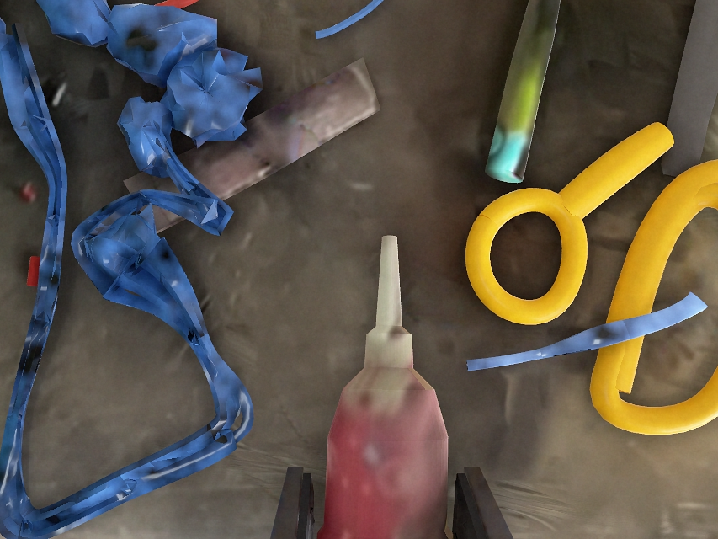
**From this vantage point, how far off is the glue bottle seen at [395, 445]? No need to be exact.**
13 cm or so.

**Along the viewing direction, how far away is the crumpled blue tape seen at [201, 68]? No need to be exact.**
The crumpled blue tape seen at [201, 68] sits about 17 cm away.

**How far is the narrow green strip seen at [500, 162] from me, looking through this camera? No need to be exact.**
17 cm.

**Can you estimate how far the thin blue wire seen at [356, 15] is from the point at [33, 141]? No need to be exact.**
They're about 10 cm apart.

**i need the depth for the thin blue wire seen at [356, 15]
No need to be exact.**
About 18 cm from the camera.

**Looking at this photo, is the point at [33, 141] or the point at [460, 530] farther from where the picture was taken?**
The point at [33, 141] is farther.

